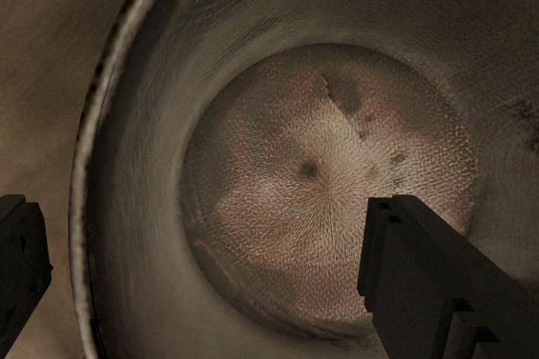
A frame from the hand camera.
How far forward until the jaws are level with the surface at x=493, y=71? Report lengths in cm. Roughly 10.3 centimeters
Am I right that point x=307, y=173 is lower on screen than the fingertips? No
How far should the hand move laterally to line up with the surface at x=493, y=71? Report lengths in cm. Right by 9.9 centimeters
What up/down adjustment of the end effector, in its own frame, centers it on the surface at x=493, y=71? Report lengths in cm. Up by 1.2 centimeters
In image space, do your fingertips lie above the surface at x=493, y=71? No
